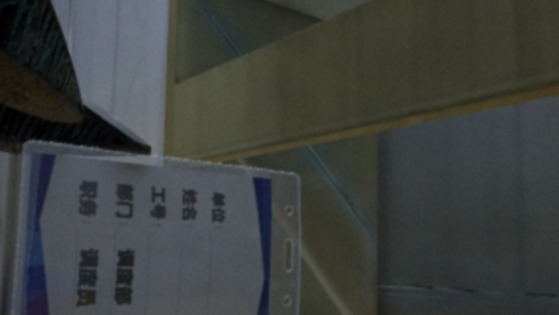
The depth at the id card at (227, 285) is 8.8 in.
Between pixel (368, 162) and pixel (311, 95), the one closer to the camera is pixel (311, 95).
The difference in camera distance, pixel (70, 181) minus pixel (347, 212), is -10.4 in.
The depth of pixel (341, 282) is 17.4 in.
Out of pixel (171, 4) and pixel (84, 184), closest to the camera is pixel (84, 184).
